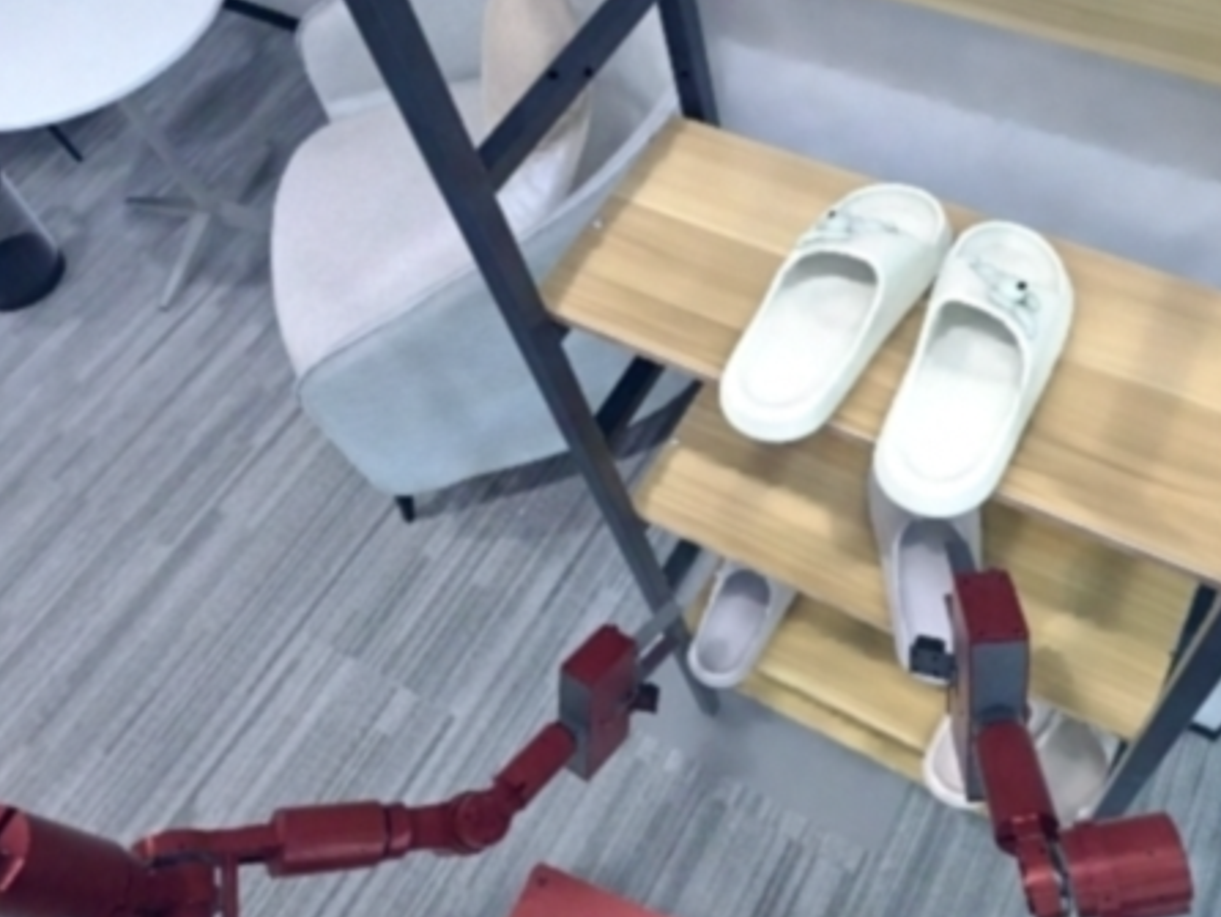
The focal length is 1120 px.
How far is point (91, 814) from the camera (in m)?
1.768
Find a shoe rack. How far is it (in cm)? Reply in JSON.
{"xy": [1151, 505], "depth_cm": 77.2}
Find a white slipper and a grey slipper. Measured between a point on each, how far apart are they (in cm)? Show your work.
White slipper: pixel (841, 277), depth ≈ 87.4 cm
Grey slipper: pixel (726, 639), depth ≈ 150.0 cm
Gap in the image plane ≈ 44.8 cm
Depth gap = 150.0 − 87.4 = 62.6 cm
Distance = √(gap in the image plane² + depth gap²) = √(44.8² + 62.6²) = 77.0 cm
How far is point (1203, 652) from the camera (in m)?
0.759
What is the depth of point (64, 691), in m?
1.885
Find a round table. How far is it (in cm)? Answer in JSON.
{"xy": [39, 4], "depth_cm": 193.9}
